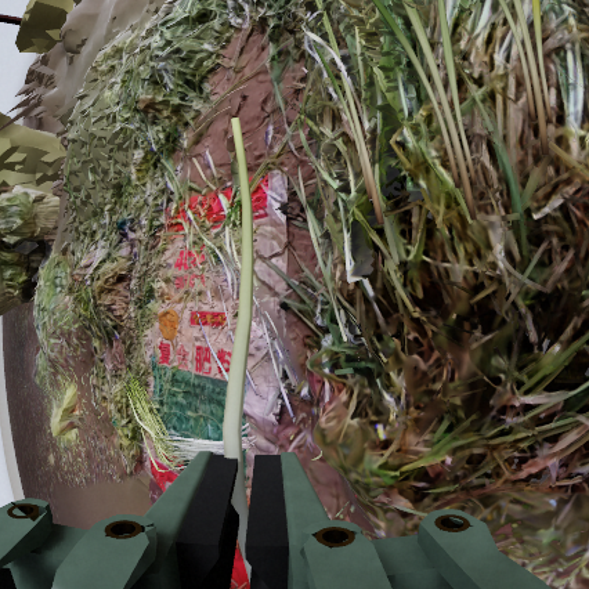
What distance is the loose pale stalk at (246,296) from the camera at? Give it in inches.
4.1 inches
What distance is point (515,309) from the camera at? Give it in inches.
11.1 inches
What distance is point (260,347) from the camera at? Give it in inches.
27.4 inches
What distance is point (418,427) from the camera at? Give it in inches.
14.8 inches
What distance is point (492,533) from the camera at? Give it in inches.
13.4 inches
What distance is point (494,516) from the camera at? Give it in inches.
13.2 inches
Which object has the greater depth, point (575,130) or point (374,339)?
point (374,339)
